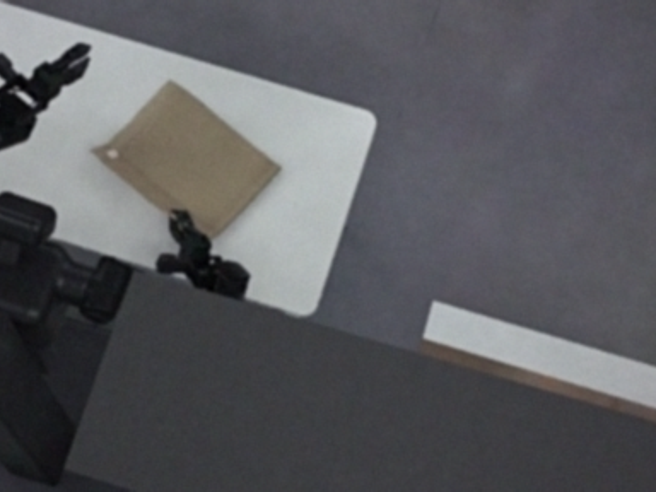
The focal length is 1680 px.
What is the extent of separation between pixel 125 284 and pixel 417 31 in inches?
78.82

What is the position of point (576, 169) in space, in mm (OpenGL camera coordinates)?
(787, 241, -5348)

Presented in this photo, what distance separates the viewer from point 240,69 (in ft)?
17.879

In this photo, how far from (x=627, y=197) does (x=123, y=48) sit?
1.712 metres

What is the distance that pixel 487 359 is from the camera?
5.139m

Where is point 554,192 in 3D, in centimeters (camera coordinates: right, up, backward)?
(71.3, 17.0, -532.3)

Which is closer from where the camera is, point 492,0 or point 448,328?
point 448,328

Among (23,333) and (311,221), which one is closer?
(23,333)

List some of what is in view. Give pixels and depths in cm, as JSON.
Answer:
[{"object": "brown towel", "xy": [210, 154], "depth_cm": 448.9}]

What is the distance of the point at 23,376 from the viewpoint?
3.932 metres

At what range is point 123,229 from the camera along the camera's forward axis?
4.427m

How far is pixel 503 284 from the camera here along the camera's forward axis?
5.222 meters

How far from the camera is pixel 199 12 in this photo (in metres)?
5.514

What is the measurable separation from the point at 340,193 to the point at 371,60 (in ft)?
3.635

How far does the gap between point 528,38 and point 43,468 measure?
2.163 m

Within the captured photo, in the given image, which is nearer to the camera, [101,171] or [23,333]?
[23,333]

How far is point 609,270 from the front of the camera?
5.240 m

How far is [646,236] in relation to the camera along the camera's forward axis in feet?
17.317
